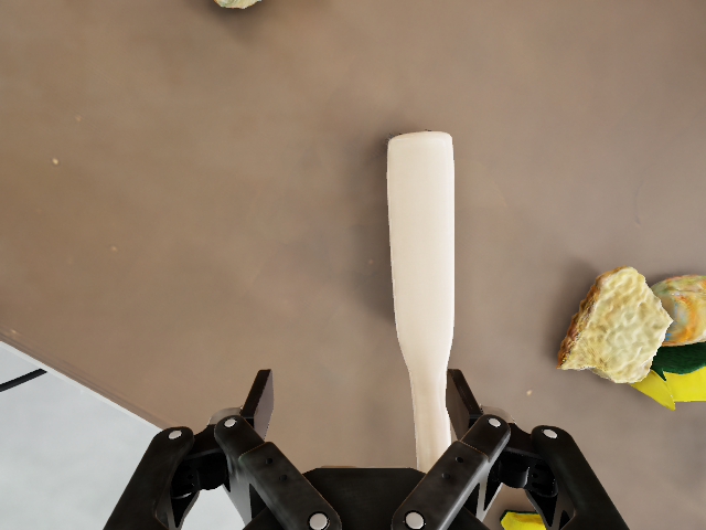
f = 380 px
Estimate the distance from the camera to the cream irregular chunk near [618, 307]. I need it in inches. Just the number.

10.2

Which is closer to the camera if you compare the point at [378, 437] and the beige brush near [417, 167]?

beige brush near [417, 167]

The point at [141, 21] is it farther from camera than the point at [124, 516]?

Yes.

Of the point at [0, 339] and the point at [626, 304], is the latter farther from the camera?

No.

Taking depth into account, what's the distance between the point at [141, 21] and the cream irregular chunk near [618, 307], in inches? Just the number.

14.5

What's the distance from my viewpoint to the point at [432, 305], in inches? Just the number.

9.3

